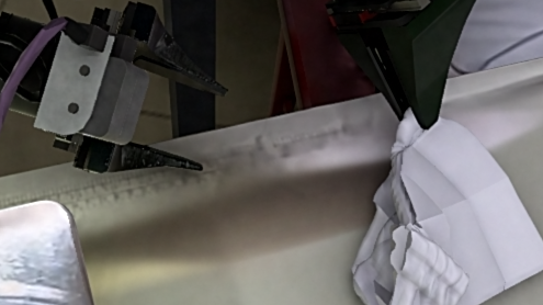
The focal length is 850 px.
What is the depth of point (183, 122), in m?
0.93
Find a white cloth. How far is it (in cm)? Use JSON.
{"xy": [440, 187], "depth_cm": 52.6}
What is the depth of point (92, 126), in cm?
43.3
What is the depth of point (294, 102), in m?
1.32
